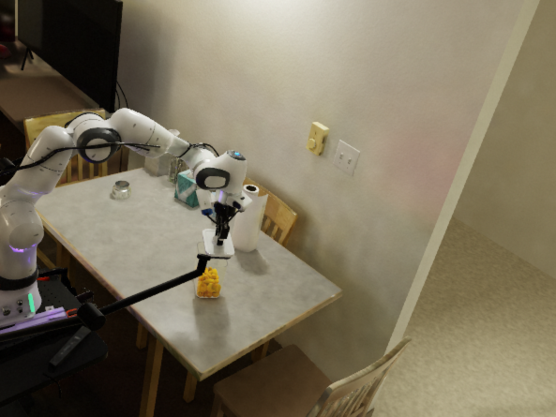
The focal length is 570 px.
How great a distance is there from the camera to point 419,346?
10.881ft

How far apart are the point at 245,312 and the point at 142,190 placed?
0.90 m

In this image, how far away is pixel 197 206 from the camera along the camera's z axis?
2.69 metres

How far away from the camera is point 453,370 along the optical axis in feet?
10.49

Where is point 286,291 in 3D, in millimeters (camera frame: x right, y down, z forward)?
(34, 329, 2283)

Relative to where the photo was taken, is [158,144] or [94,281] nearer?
[158,144]

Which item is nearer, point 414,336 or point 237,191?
point 237,191

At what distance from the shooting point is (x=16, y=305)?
1.83m

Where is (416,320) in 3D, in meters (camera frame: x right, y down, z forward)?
(0.852, 0.690, 3.509)

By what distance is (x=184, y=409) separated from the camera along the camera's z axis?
2.64 meters

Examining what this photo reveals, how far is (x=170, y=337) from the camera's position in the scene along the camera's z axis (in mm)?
1954

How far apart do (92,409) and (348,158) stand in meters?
1.54

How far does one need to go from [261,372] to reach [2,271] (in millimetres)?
1040

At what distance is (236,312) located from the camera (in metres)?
2.12

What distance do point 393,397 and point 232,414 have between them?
3.597 ft

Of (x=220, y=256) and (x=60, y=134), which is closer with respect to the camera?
(x=60, y=134)

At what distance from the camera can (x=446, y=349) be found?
3.34 meters
